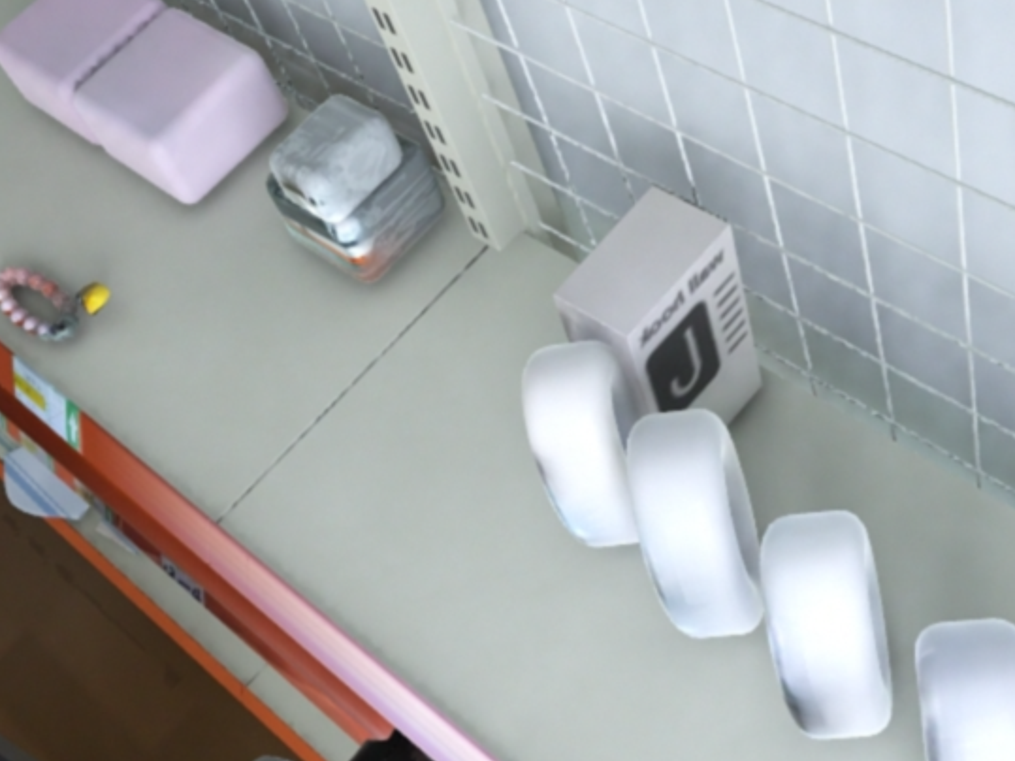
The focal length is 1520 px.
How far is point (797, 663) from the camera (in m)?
0.731
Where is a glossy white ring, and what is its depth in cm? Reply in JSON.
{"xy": [676, 488], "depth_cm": 76.4}
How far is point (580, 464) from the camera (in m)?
0.820
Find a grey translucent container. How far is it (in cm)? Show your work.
Position in the image: (405, 194)
Opposite edges: (294, 236), (440, 186)
Size in the image = √((440 - 294)² + (236 - 186)²) = 154 px
Real size ≈ 11.8 cm
Distance from the camera = focal length × real size / size in the image = 1520 × 11.8 / 154 = 116.5 cm
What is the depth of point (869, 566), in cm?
78.2
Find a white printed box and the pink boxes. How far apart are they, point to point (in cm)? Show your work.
White printed box: pixel (692, 338), depth ≈ 88.1 cm
Pink boxes: pixel (164, 87), depth ≈ 118.7 cm
Gap across the image ≈ 43.0 cm
Depth gap = 118.7 - 88.1 = 30.6 cm
Straight-line distance = √(gap across the image² + depth gap²) = √(43.0² + 30.6²) = 52.8 cm
